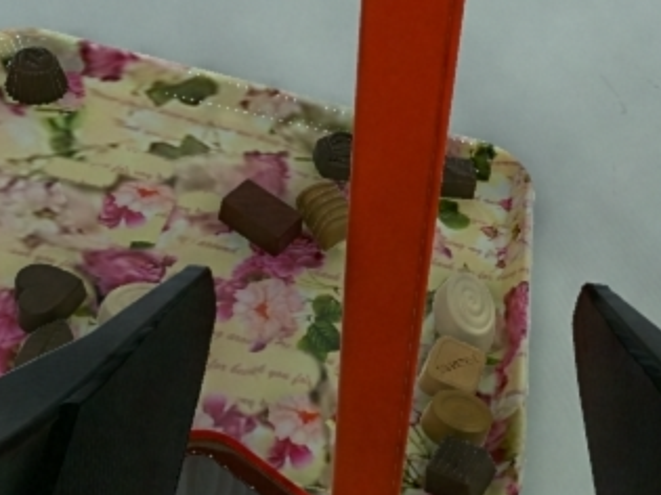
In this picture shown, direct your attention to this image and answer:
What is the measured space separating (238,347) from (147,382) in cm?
25.7

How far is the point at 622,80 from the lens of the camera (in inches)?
21.49

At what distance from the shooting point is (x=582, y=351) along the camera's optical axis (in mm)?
144

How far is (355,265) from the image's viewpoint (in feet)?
0.431

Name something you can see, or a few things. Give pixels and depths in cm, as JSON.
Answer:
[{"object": "dark chocolate", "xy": [30, 74], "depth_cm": 43.5}, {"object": "lettered caramel chocolate", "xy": [462, 372], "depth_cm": 36.8}, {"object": "white swirl chocolate", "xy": [471, 324], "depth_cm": 38.2}]

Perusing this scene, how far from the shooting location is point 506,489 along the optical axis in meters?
0.337

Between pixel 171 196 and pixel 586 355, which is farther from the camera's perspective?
pixel 171 196

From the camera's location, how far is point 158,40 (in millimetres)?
498

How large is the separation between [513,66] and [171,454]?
1.473ft

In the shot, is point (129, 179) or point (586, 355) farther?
point (129, 179)

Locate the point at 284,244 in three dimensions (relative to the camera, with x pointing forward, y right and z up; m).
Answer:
(0.407, -0.021, 0.002)

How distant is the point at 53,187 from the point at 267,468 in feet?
0.642

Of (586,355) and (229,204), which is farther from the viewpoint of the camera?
(229,204)

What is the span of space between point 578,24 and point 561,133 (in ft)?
0.411

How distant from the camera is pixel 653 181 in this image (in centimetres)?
48.7

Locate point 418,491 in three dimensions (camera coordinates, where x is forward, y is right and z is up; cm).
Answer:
(34.7, 3.6, -9.6)

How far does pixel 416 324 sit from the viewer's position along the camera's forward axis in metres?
0.136

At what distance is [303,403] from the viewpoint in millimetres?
364
